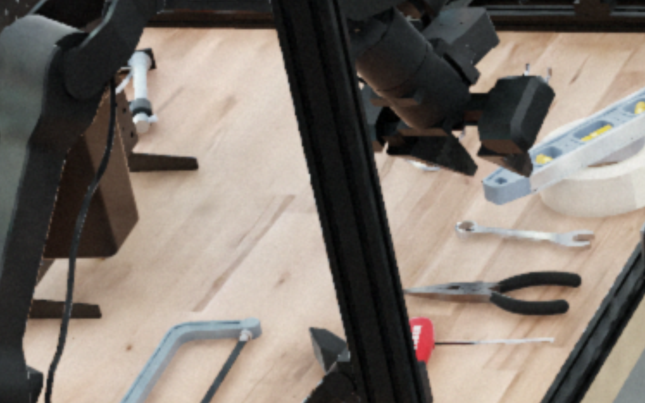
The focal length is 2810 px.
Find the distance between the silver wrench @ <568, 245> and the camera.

7.6 ft

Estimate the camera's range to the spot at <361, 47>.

7.1 ft

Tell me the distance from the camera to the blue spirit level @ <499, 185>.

7.7 ft

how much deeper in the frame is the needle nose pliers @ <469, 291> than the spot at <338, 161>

1.7 ft

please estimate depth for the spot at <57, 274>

8.1 ft

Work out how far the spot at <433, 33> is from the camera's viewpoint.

7.4 ft

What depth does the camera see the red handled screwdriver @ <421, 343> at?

7.3 ft

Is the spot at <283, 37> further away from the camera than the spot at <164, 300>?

No

